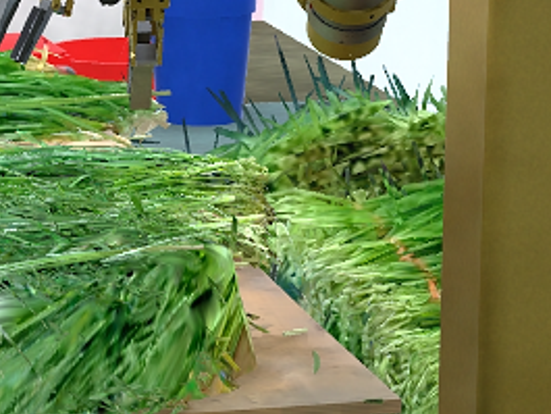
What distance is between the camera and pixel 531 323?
10.997 ft

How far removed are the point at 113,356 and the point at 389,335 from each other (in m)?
1.43

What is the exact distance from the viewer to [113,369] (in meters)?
2.67

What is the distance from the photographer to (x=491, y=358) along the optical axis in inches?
131.87

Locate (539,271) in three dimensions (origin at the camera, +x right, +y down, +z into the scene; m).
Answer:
(0.299, 0.073, 3.340)

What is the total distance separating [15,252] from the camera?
2.74m

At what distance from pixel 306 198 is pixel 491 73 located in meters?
1.23

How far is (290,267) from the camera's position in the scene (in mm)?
4496

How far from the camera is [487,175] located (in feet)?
10.85

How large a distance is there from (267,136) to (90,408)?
2444 millimetres

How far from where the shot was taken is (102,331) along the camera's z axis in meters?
2.67

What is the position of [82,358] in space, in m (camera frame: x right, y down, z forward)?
(-0.175, 0.138, 2.657)

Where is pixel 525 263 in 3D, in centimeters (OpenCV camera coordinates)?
(28.2, 6.3, 333.3)

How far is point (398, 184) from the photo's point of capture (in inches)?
184.27

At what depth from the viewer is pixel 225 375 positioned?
9.034 ft

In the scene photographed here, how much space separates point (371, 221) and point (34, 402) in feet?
5.90

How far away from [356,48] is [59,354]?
424 mm

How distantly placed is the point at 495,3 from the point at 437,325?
0.97 meters
